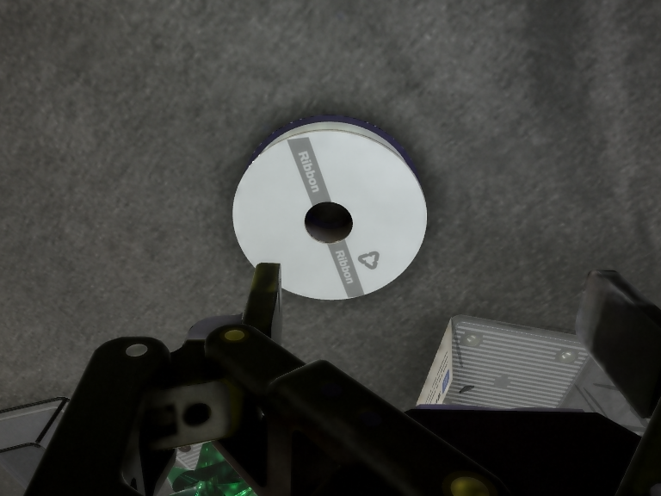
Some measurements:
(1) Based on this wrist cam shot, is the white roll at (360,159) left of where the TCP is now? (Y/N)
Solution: Y
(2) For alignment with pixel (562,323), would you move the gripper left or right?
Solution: right
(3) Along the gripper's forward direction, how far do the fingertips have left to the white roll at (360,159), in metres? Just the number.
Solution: 0.062
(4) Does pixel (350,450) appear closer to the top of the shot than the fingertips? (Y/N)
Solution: N
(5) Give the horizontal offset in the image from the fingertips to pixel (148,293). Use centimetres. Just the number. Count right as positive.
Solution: -12.4
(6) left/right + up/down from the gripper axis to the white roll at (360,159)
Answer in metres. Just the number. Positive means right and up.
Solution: [-0.017, 0.022]
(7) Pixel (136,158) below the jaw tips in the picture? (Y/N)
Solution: N
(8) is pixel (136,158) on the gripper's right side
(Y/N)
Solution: N
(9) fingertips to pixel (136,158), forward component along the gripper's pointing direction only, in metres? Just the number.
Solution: 0.088
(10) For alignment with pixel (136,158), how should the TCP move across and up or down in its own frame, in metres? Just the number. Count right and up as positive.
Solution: [-0.116, 0.017]
